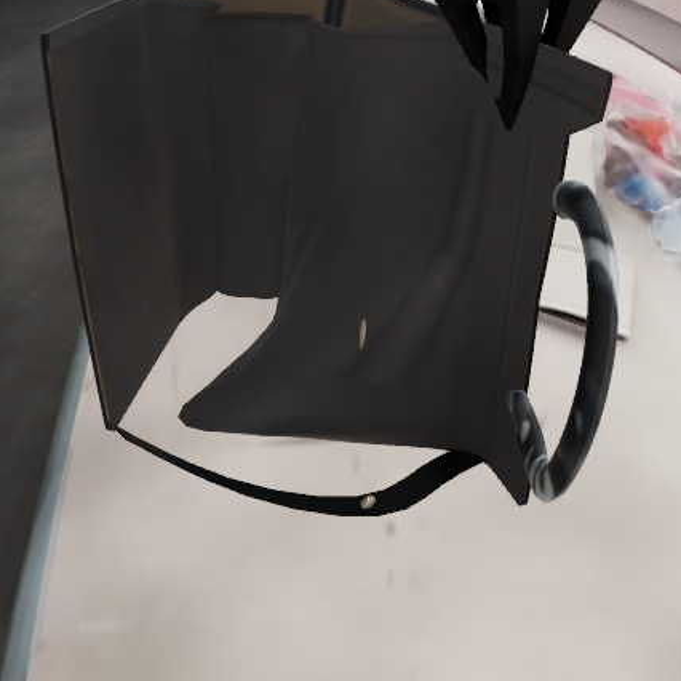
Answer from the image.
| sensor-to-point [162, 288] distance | 41.5 centimeters |
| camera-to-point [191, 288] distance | 45.9 centimeters |
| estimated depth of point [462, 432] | 38.4 centimeters |
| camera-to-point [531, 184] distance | 30.7 centimeters |
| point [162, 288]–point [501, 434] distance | 21.4 centimeters |
